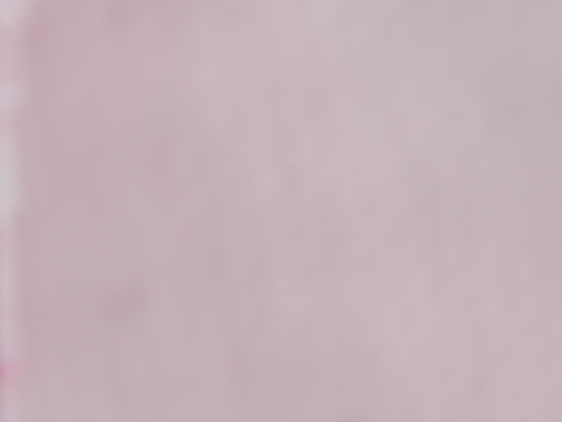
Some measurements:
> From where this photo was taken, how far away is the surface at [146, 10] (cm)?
Looks like 11.6 cm.
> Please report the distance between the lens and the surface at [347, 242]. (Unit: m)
About 0.127 m from the camera.
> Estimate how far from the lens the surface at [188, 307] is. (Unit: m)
Estimated at 0.121 m.
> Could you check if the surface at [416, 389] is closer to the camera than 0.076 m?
no
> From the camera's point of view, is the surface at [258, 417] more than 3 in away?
yes
